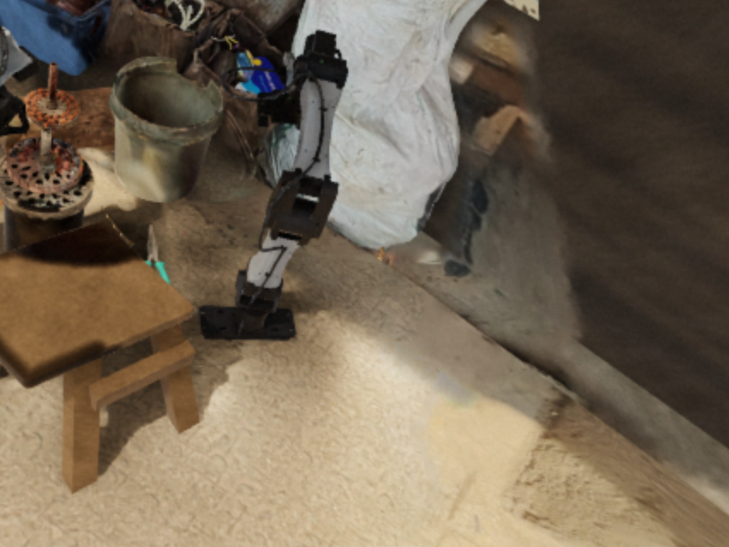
Question: Please tell me the depth of the orange segmented disc at <59, 114> as seen from the camera. Answer in centimeters. Format: JSON
Answer: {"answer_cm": 167}

Question: need width of the grey plastic bucket
Answer in centimeters. Format: JSON
Answer: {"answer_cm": 22}

Question: What depth does the camera see the small wooden stand at <88, 309> at in centimeters? Format: JSON
Answer: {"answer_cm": 113}

Question: In this picture, how far from the camera is the grey plastic bucket in centimeters? Format: JSON
Answer: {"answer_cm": 154}

Question: Report the depth value at the rusty slotted disc at <42, 155>. Answer in centimeters. Format: JSON
Answer: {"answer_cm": 127}

